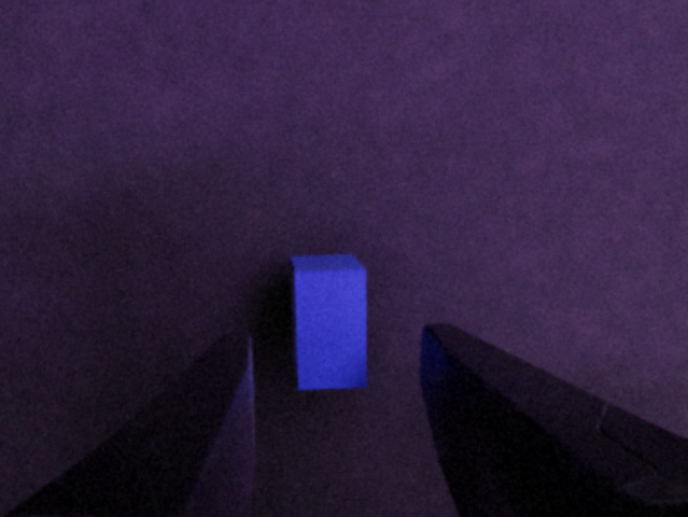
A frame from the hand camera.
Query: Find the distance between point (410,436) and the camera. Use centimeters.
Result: 15.3 cm
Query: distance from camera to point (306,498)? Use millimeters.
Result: 152 mm
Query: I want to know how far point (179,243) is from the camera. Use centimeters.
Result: 13.9 cm
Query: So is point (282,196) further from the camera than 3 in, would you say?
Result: Yes
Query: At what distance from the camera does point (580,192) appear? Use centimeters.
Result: 14.8 cm
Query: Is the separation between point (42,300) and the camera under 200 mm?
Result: Yes
